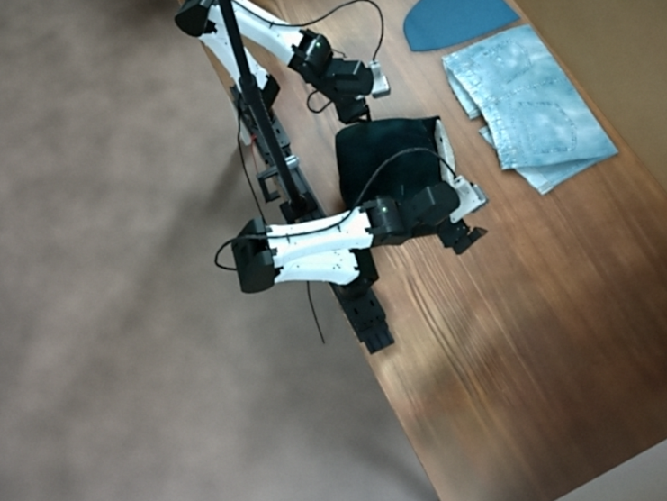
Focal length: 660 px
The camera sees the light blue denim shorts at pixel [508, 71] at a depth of 5.5 ft.
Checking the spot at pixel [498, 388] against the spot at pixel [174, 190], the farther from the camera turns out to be the spot at pixel [174, 190].
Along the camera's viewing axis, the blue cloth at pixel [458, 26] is 5.8 ft out.
